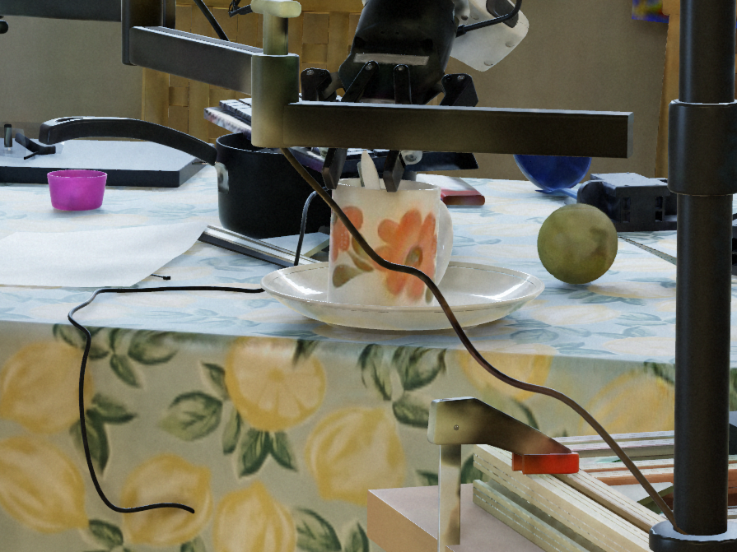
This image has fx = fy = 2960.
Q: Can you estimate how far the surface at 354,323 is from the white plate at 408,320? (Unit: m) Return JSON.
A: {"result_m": 0.04}
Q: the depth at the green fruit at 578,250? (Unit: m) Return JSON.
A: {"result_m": 2.42}
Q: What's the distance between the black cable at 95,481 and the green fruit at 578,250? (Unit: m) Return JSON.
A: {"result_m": 0.46}
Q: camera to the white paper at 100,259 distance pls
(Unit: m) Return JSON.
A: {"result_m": 2.53}
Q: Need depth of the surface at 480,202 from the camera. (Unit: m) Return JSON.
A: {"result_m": 2.88}
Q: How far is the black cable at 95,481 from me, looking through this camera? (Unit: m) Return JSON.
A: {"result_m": 2.22}
